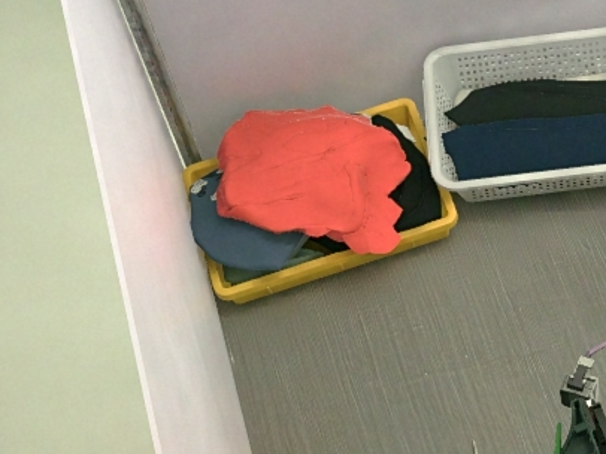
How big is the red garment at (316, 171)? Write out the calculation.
Physical span ≈ 26.6 cm
Edge pixels: (219, 147), (391, 191)
Span in the image = sqrt((391 - 219)^2 + (191 - 147)^2) = 178 px
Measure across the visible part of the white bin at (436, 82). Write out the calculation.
Physical span ≈ 25.1 cm
Edge pixels: (533, 35), (552, 192)
Span in the image = sqrt((552 - 533)^2 + (192 - 35)^2) = 158 px
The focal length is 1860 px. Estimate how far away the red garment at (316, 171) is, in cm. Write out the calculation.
Depth = focal length * physical span / span in the image = 1860 * 26.6 / 178 = 278.0 cm
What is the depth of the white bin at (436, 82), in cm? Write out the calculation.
Depth = focal length * physical span / span in the image = 1860 * 25.1 / 158 = 295.5 cm
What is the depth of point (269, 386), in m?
2.72
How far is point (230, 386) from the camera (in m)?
2.63
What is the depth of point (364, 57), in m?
2.88
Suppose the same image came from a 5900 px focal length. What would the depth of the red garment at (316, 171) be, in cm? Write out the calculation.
Depth = focal length * physical span / span in the image = 5900 * 26.6 / 178 = 881.7 cm
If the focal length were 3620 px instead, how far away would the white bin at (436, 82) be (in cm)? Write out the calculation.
Depth = focal length * physical span / span in the image = 3620 * 25.1 / 158 = 575.1 cm
